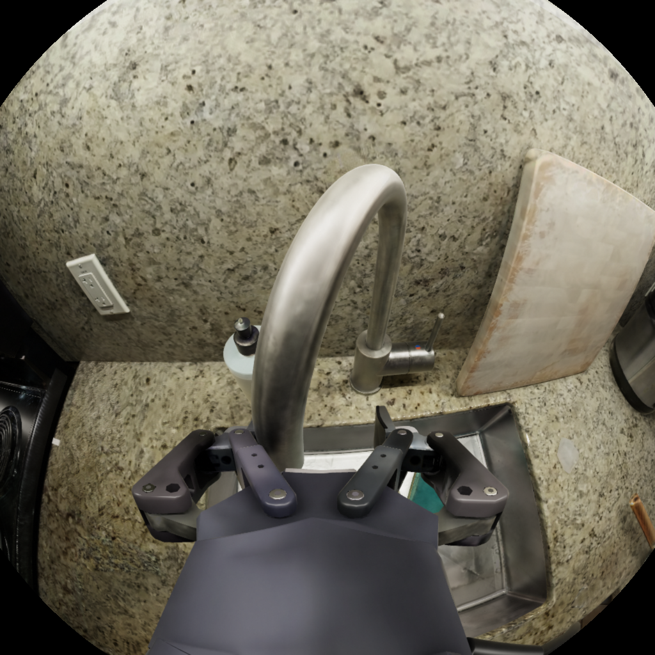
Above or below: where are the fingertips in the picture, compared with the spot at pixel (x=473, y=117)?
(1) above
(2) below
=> 2
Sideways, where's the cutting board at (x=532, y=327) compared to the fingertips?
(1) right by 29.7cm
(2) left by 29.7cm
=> 1
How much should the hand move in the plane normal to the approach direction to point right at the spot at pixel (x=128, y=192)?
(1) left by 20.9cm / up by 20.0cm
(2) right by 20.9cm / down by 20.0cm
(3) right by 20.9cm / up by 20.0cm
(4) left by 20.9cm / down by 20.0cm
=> 1
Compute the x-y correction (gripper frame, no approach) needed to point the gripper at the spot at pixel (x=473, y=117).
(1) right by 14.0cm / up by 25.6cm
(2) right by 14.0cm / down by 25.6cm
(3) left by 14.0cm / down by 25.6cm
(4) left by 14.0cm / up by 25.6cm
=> 1
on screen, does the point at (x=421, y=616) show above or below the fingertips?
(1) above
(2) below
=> 2
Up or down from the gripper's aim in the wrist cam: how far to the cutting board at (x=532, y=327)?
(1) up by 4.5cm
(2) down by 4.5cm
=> 1
